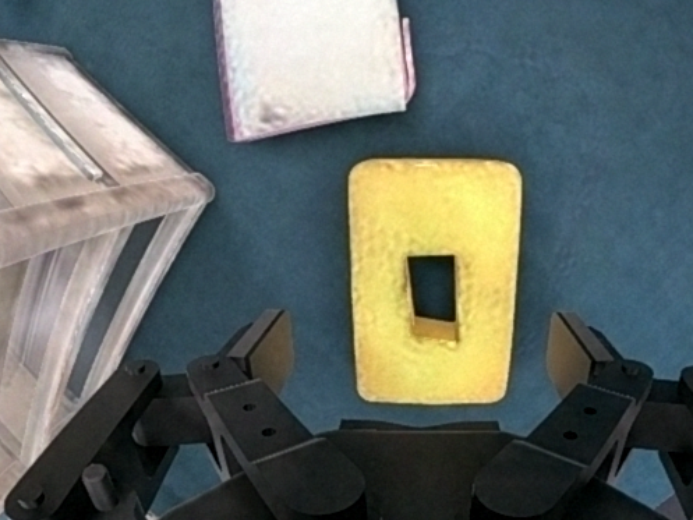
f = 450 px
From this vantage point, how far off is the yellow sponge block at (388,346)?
0.198 metres
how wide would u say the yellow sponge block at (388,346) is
0.069 metres
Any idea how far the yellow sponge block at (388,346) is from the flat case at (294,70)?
0.125 metres
